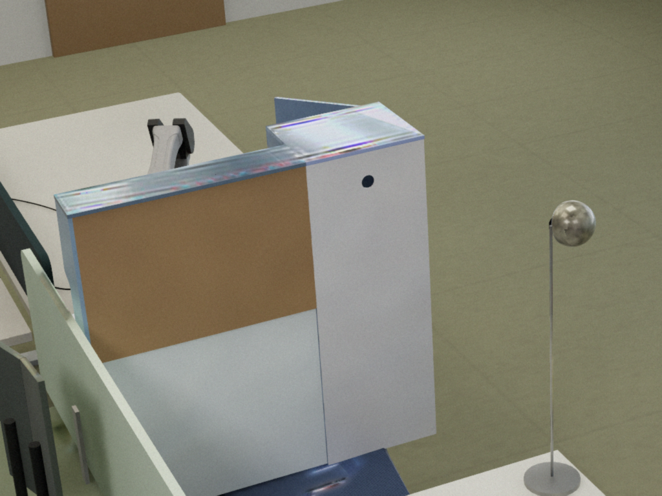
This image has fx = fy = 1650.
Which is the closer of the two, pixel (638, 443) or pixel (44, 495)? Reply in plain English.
For pixel (638, 443) versus pixel (44, 495), closer to the camera is pixel (44, 495).

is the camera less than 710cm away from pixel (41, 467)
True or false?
true

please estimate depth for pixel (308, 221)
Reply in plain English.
The picture puts pixel (308, 221) at a depth of 359cm.

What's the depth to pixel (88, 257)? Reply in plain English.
The z-distance from the camera to pixel (88, 257) is 341cm.

